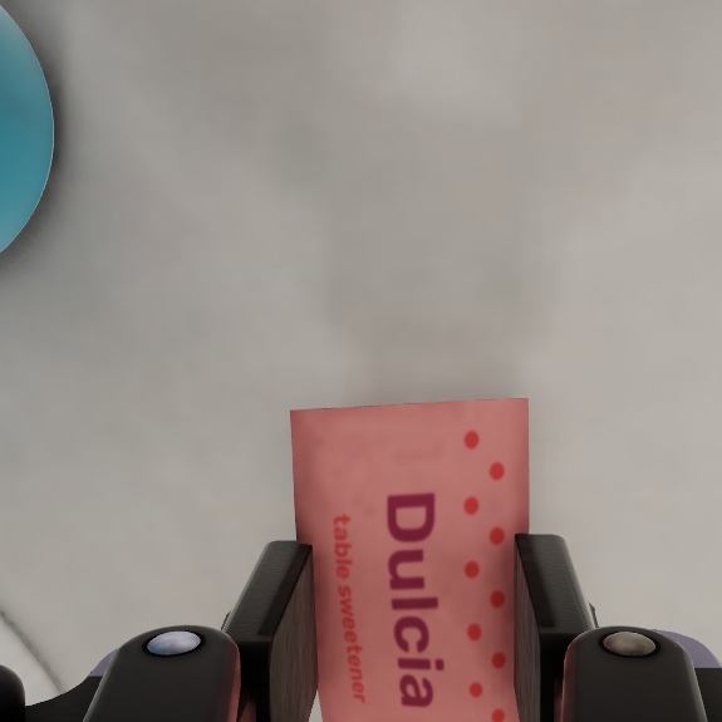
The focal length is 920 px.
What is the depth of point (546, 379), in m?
0.178
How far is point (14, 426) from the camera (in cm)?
18.4
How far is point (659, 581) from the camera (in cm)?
18.2
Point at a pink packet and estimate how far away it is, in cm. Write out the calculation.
Pixel: (402, 491)
Edge pixels: (313, 564), (513, 560)
Apparent size = √((513 − 313)² + (564 − 560)²) = 200 px
Physical size ≈ 2.8 cm
Depth = focal length × physical size ÷ apparent size = 920 × 2.8 ÷ 200 = 12.9 cm
